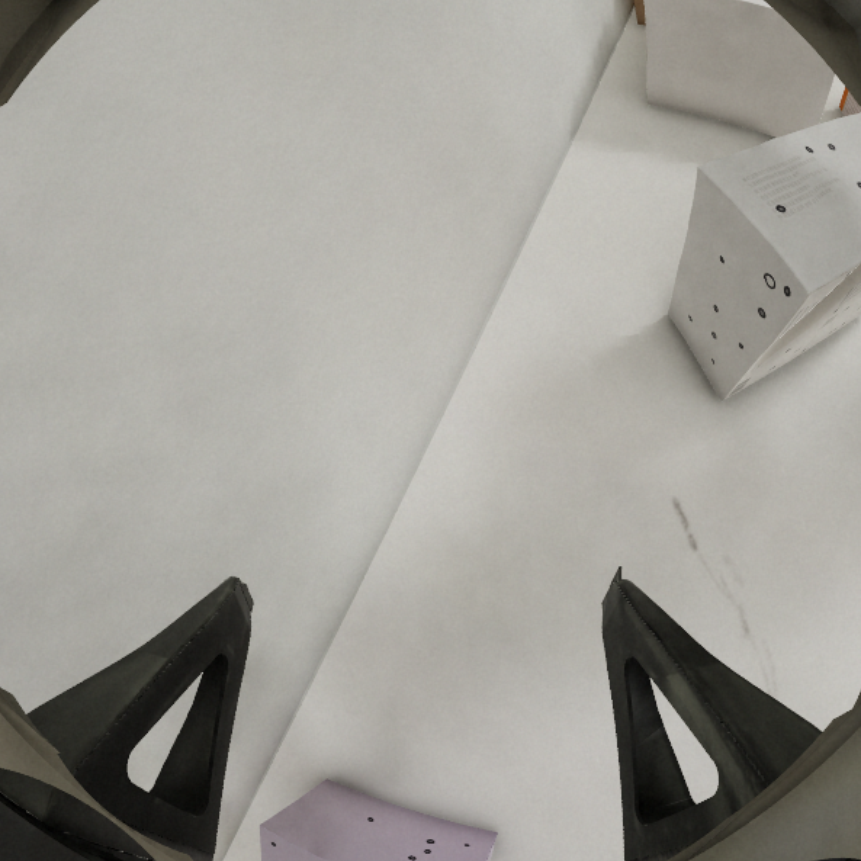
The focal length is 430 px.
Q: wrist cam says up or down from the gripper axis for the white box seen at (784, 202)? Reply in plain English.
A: Up, toward the white box seen at (784, 202).
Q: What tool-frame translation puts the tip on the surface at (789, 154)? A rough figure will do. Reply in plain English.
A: About 16 cm right, 13 cm up and 10 cm forward.
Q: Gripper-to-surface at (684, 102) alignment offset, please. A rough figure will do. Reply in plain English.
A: 23 cm right and 21 cm up in the gripper frame.
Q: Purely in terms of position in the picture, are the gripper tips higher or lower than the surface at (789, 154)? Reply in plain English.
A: The gripper tips are lower in the picture.
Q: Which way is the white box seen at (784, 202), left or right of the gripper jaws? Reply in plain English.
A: Right for the white box seen at (784, 202).
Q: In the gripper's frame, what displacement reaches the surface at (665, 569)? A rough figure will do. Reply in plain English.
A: The TCP reaches the surface at (665, 569) after a tool-frame translation of 14 cm right, 10 cm down and 9 cm forward.
